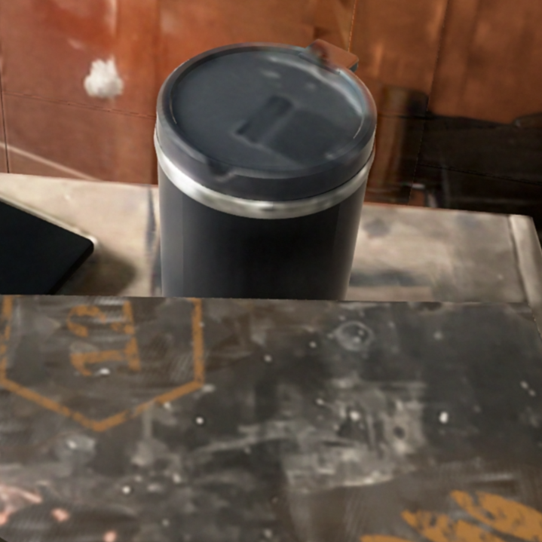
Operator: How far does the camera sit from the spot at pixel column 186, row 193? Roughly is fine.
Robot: 20 in.
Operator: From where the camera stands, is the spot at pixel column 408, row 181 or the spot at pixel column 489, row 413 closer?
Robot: The spot at pixel column 489, row 413.
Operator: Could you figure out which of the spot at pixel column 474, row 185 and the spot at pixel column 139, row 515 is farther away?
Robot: The spot at pixel column 474, row 185.
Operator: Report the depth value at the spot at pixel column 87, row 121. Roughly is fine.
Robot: 57 in.
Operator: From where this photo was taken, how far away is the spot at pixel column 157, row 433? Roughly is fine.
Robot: 14 in.
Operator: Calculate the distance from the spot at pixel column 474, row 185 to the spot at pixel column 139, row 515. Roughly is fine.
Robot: 43 in.
